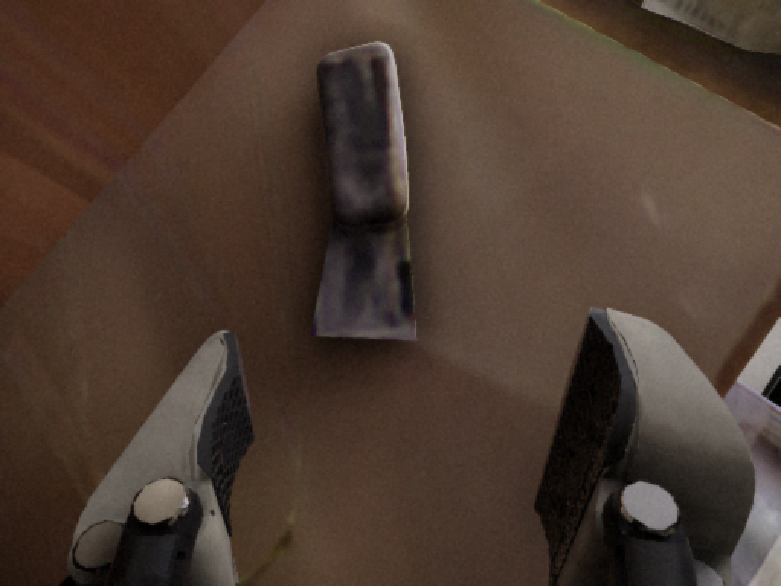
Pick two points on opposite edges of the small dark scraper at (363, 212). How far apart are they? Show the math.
True size: about 9.4 cm
Opposite edges: (363, 44), (363, 338)
Size in pixels = 338 - 44 = 294 px
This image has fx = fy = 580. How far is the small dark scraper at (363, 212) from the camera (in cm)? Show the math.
Depth = focal length * true size / size in pixels = 580 * 9.4 / 294 = 18.5 cm
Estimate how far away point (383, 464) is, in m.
0.17
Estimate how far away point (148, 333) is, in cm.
18.8
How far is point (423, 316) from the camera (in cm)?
17.6
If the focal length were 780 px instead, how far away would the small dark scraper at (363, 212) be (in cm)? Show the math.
Depth = focal length * true size / size in pixels = 780 * 9.4 / 294 = 24.9 cm
